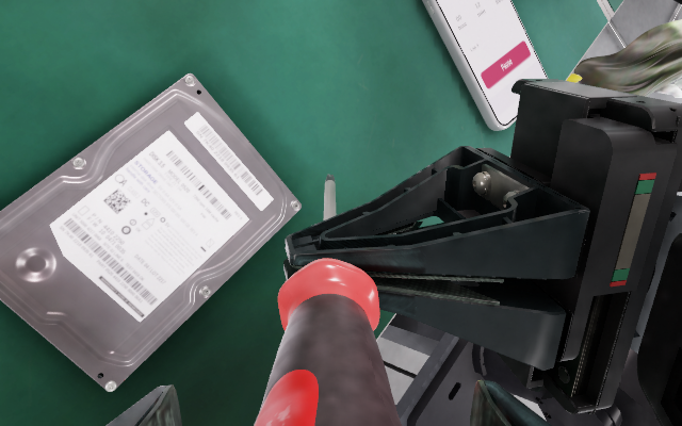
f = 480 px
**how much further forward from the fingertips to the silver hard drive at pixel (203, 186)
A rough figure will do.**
roughly 18 cm

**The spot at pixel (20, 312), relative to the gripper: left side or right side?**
left

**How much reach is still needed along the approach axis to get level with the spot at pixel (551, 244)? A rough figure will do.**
roughly 4 cm

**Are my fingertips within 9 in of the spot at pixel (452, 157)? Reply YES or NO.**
YES

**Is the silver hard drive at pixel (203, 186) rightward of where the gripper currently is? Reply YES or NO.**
NO

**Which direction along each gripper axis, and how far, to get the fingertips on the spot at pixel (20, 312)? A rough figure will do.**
left 15 cm, down 6 cm, forward 13 cm

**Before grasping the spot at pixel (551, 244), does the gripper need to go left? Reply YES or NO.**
NO

